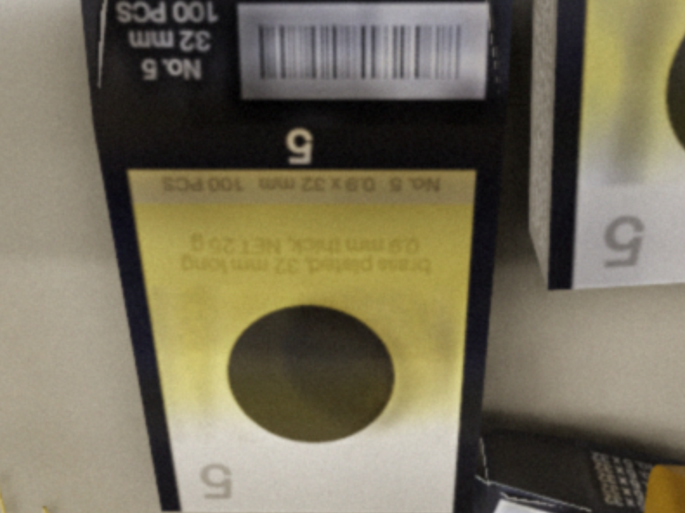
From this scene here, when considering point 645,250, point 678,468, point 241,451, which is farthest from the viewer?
point 241,451

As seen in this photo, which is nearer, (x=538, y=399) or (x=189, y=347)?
(x=189, y=347)

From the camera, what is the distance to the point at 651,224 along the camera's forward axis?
11.2cm

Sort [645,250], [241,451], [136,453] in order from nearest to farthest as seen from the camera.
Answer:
[645,250] < [241,451] < [136,453]

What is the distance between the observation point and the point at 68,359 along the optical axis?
0.490ft

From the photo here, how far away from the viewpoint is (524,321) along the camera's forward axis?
14.2 centimetres

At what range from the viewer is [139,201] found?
0.372 ft

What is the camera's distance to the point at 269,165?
0.361ft

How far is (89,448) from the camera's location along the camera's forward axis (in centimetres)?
15.9

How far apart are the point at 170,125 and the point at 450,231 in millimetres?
37

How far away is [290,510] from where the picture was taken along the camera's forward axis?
0.140 meters

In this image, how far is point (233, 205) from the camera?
0.113 m

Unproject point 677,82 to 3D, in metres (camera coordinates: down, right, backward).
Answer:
(-0.020, 0.039, -0.103)

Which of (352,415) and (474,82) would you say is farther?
(352,415)

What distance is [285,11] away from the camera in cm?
10.4

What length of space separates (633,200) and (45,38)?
0.266 feet

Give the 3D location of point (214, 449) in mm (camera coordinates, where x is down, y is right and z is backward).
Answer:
(30, -20, -134)

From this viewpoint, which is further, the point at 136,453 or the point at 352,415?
the point at 136,453

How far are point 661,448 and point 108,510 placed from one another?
0.338 feet

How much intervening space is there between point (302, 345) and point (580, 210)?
0.138ft

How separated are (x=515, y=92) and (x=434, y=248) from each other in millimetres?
26

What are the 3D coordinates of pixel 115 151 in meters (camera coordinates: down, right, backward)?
(-0.013, -0.028, -0.110)
